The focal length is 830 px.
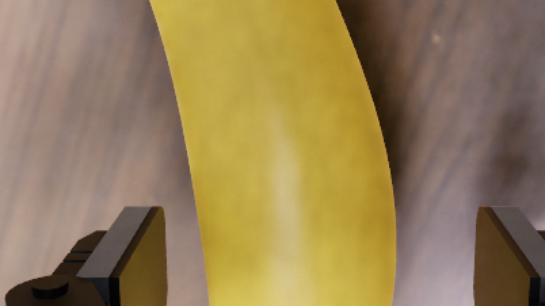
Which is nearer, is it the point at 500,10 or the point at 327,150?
the point at 327,150

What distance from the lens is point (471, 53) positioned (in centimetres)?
17.3

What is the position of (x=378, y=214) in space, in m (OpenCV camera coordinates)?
(0.020, 0.012, 0.157)

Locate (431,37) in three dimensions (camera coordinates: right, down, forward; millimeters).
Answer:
(34, -25, 174)

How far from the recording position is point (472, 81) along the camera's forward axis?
174 millimetres

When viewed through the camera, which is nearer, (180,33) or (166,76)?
(180,33)

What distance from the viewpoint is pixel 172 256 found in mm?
201

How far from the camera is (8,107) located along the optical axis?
203 millimetres

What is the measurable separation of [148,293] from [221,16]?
5.0 centimetres

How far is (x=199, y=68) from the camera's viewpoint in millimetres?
148

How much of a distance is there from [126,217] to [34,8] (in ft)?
0.23

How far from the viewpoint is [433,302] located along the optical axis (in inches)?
7.37

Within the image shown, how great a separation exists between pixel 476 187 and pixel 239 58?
0.07m

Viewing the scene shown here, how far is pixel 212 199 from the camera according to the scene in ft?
0.50

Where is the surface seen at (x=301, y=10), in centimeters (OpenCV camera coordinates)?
(0.5, -2.6, 14.8)

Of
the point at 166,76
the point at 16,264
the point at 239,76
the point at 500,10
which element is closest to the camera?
the point at 239,76

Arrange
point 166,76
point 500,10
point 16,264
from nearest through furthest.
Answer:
1. point 500,10
2. point 166,76
3. point 16,264

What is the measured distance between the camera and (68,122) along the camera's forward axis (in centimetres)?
20.0

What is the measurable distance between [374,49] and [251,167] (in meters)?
0.05

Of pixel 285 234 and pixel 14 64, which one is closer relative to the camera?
pixel 285 234

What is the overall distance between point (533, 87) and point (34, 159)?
0.12 meters

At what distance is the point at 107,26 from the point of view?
7.57 inches
